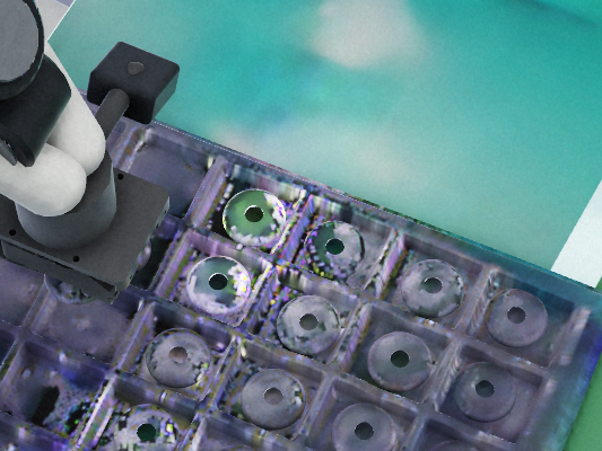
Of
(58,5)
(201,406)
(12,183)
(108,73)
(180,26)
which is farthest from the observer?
(58,5)

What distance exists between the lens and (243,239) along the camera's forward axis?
1.507 metres

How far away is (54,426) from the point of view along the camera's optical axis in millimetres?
1457

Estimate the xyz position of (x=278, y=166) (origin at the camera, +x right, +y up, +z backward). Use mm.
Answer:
(-15, 39, -1537)

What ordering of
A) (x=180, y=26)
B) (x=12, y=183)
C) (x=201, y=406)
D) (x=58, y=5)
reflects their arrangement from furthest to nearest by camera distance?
(x=58, y=5)
(x=180, y=26)
(x=201, y=406)
(x=12, y=183)

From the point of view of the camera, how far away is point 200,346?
4.835ft

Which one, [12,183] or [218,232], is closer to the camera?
[12,183]

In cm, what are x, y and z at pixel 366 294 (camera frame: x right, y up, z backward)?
(4.1, -4.4, -148.3)

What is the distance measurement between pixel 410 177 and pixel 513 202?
6.9cm

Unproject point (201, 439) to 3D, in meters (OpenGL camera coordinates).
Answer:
(-0.062, -0.133, -1.451)

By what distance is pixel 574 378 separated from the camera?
146.0 cm

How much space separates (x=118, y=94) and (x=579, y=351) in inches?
13.45

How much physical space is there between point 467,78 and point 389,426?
25.8cm

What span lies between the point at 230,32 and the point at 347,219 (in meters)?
0.162

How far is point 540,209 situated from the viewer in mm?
1525

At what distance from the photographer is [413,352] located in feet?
4.829

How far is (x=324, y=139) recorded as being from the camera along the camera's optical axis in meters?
1.546

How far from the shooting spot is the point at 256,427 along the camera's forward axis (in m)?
1.447

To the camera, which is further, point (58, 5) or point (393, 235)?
point (58, 5)

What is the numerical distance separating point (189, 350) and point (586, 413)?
0.828ft

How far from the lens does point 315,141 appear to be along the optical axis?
1.545 metres

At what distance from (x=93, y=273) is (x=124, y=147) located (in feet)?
0.732

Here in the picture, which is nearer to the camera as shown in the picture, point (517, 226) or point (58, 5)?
point (517, 226)
